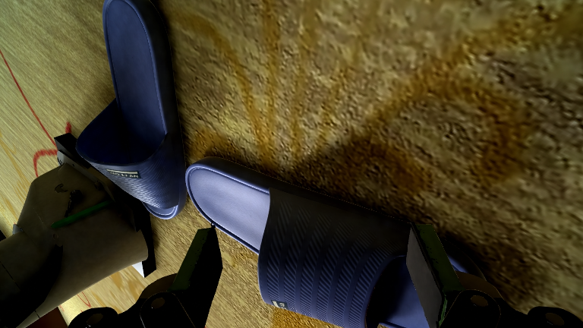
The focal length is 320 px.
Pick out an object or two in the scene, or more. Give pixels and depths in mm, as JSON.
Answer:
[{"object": "blue sandal", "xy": [130, 147], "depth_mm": 375}]

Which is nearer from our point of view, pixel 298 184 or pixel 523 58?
pixel 523 58

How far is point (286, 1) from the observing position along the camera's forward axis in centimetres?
18.9

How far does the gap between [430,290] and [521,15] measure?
0.114 m

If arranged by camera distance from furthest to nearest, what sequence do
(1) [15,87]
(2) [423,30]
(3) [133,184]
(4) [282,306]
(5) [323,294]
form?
(1) [15,87] > (3) [133,184] > (4) [282,306] > (5) [323,294] > (2) [423,30]

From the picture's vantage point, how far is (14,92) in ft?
1.997

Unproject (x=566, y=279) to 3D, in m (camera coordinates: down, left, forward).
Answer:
(0.058, -0.138, 0.162)

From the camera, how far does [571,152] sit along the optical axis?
0.456ft

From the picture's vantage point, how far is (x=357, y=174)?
212 millimetres

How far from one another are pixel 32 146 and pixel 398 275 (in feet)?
2.676

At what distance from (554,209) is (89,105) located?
484mm

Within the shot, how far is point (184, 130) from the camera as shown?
12.41 inches

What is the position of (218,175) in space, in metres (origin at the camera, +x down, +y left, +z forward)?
(0.010, 0.064, 0.281)

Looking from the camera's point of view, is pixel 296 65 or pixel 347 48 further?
pixel 296 65

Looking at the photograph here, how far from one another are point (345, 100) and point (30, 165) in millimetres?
908

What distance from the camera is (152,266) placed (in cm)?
54.0

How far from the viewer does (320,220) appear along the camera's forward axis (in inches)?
8.09

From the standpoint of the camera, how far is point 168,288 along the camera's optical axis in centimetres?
11.2
